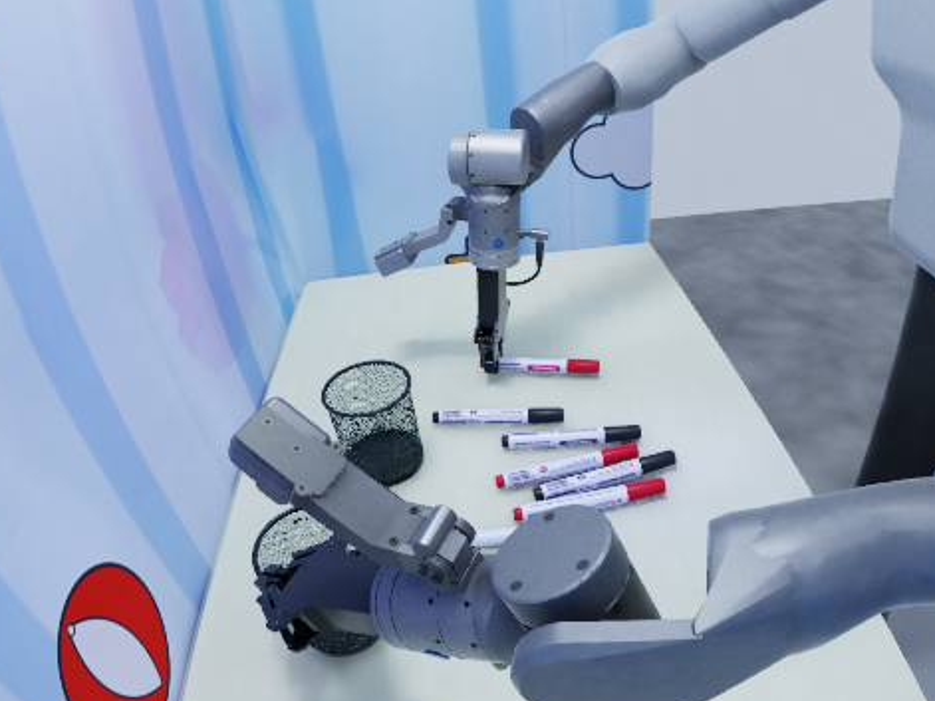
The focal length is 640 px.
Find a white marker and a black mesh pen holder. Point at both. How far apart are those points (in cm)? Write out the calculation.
White marker: at (536, 473), depth ≈ 61.2 cm
Black mesh pen holder: at (388, 443), depth ≈ 68.8 cm
Offset in the image plane ≈ 16.2 cm
Depth offset = 68.8 - 61.2 = 7.6 cm
Total distance = √(offset in the image plane² + depth offset²) = √(16.2² + 7.6²) = 17.9 cm
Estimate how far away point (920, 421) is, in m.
0.567
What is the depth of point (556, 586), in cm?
23.7
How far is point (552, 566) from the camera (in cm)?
24.9
